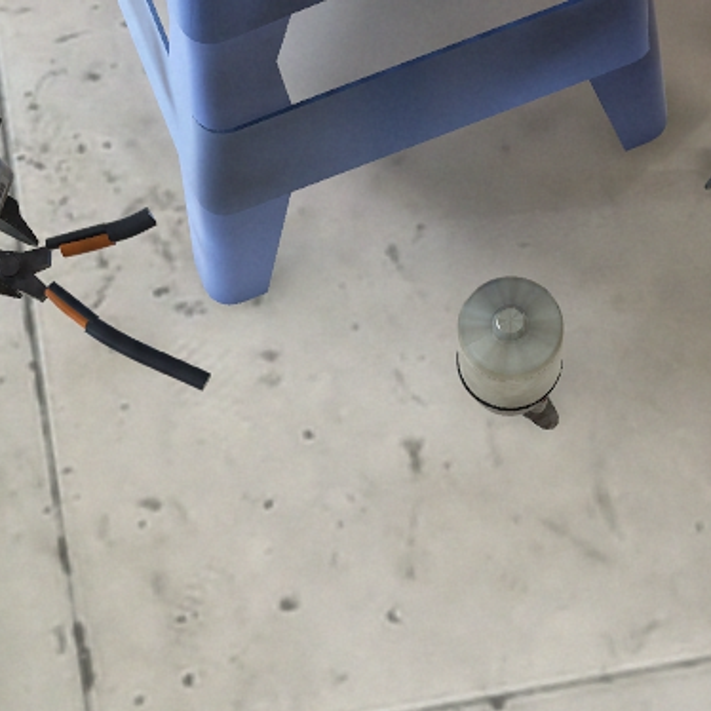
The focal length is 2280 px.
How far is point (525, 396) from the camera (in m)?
1.276
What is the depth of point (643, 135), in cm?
137.1
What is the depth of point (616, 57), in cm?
126.6
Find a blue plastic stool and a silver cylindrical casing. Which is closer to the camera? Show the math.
Blue plastic stool: pixel (221, 42), depth: about 111.1 cm
Silver cylindrical casing: pixel (527, 350), depth: about 123.6 cm
Comparison: 111.1 < 123.6
Closer to the camera: blue plastic stool
